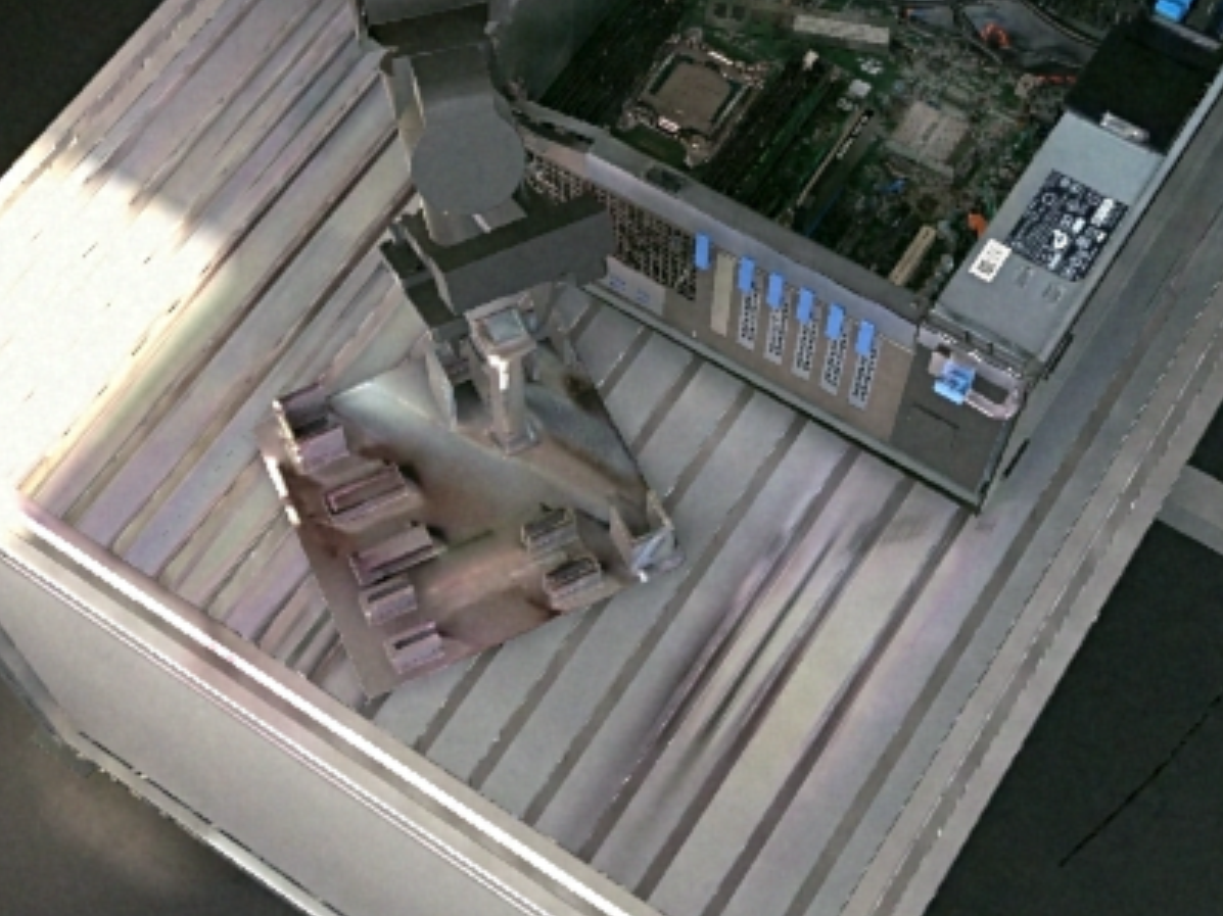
In reality, the grey parts holder tray is 22cm wide.
